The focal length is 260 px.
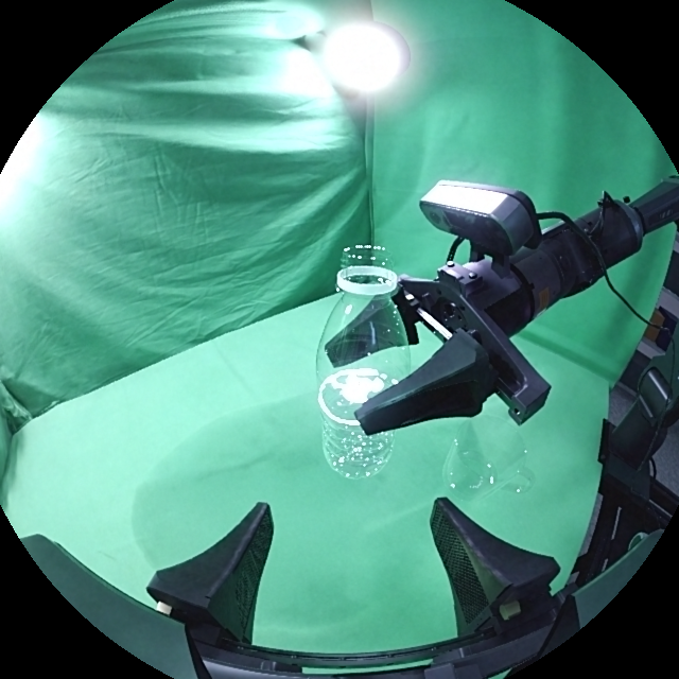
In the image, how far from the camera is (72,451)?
0.815ft

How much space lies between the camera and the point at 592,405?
1.106ft

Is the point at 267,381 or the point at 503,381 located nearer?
the point at 503,381

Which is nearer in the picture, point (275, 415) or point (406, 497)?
point (406, 497)

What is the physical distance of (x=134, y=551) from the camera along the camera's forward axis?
16.3 cm

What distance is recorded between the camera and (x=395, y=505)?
25.3 cm

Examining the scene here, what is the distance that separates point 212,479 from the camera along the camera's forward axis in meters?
0.272

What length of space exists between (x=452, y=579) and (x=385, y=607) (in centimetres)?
16.9

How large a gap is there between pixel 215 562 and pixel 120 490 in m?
0.334

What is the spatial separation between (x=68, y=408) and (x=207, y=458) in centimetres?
37.9

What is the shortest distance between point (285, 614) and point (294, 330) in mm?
516

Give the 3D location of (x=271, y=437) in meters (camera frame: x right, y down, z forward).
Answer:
(-0.095, 0.136, 0.336)

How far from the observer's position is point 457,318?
161mm

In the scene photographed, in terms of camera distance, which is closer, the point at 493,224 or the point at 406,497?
the point at 493,224

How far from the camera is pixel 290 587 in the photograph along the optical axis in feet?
0.561

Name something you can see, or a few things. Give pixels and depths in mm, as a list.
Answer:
- clear glass [495,447]: 269 mm
- clear water bottle [346,338]: 130 mm

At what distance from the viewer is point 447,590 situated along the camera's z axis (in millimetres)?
158

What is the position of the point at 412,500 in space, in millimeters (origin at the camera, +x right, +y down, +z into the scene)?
(85, 189, 257)
